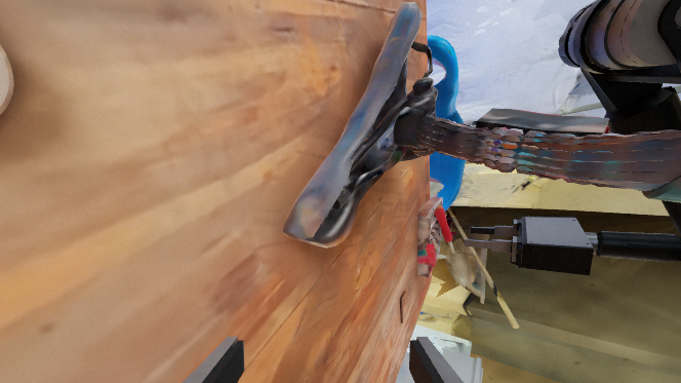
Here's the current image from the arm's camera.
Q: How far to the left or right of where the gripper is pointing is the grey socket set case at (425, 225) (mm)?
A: Right: 174 mm.
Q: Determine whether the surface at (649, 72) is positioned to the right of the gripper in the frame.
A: Yes.
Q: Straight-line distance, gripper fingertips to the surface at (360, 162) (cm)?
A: 15.8 cm.
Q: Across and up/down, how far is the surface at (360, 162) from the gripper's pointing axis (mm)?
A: Right: 23 mm and up: 95 mm.
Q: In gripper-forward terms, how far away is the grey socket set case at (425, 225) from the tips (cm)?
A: 39.9 cm.
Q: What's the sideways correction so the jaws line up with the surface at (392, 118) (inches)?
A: Right: 1.8 in.
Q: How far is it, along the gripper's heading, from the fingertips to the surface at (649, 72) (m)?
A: 0.129 m.
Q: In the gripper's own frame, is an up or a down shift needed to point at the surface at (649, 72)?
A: Up.
